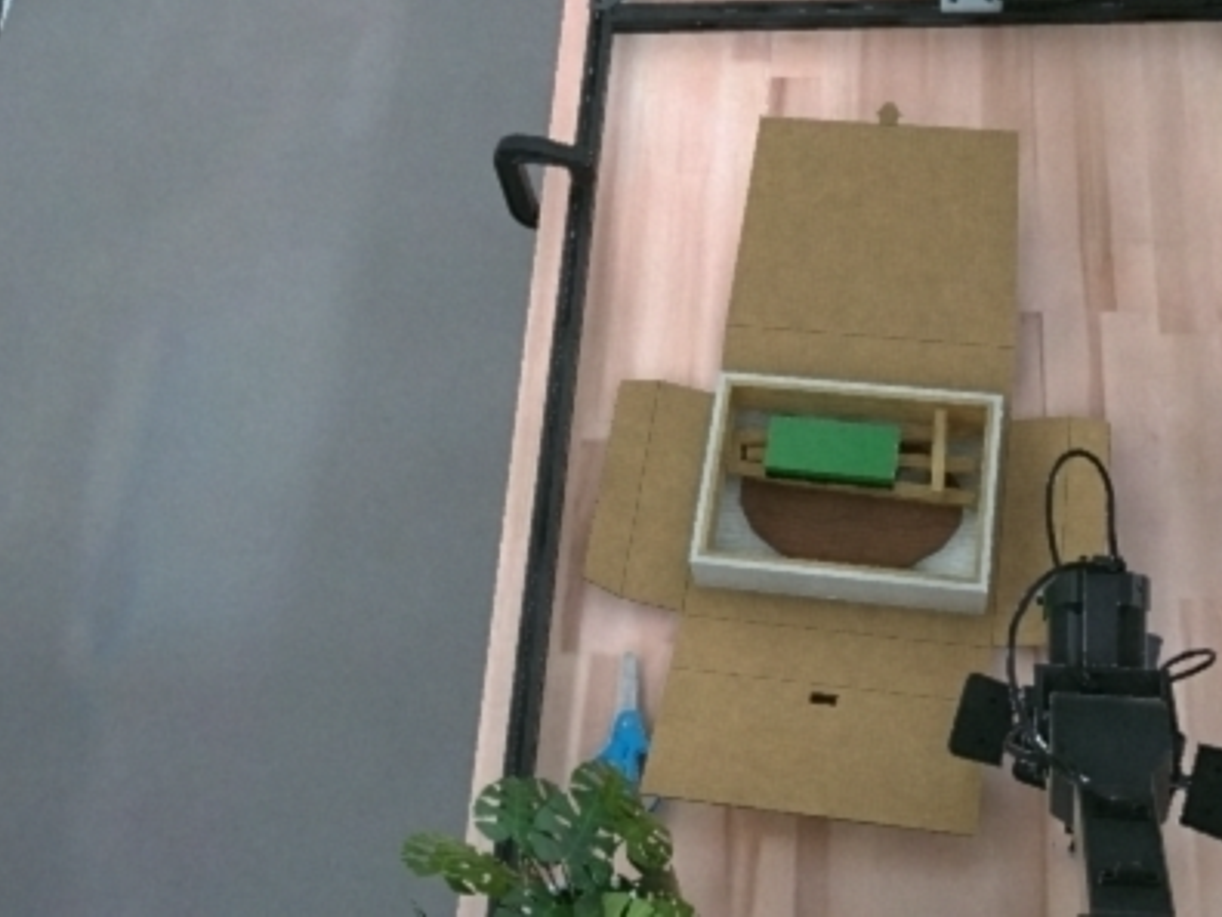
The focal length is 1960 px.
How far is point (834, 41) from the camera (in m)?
1.668
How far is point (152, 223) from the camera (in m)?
2.702
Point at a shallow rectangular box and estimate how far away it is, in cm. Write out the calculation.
Pixel: (720, 523)
Opposite edges: (704, 480), (993, 504)
Size in the image = √((993 − 704)² + (504 − 480)²) = 290 px
Real size ≈ 20.6 cm
Depth = focal length × real size ÷ size in the image = 1960 × 20.6 ÷ 290 = 139.2 cm
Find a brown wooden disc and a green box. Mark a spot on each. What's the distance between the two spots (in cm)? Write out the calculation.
Brown wooden disc: at (806, 526), depth ≈ 143.0 cm
Green box: at (856, 449), depth ≈ 142.8 cm
Offset in the image plane ≈ 6.7 cm
Depth offset = 143.0 − 142.8 = 0.2 cm
Total distance = √(offset in the image plane² + depth offset²) = √(6.7² + 0.2²) = 6.7 cm
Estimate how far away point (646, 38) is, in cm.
169.6
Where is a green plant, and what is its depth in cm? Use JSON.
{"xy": [516, 813], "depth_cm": 119.1}
